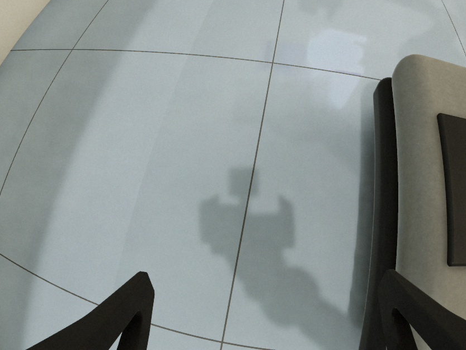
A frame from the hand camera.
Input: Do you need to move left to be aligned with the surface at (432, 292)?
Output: No
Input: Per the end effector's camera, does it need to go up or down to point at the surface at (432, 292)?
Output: Down.
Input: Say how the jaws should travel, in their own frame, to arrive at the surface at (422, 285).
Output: It's 17.3 cm right, 15.9 cm down and 9.8 cm forward.
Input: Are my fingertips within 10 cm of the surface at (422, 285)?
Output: No
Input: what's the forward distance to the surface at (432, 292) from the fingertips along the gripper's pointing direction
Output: Around 8.7 cm to go.
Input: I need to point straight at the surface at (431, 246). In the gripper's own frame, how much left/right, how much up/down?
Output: In the gripper's own frame, pointing the fingers straight at the surface at (431, 246) calls for a shift of 18.7 cm right and 12.9 cm down.
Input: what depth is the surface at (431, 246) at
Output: Roughly 26.7 cm from the viewpoint.
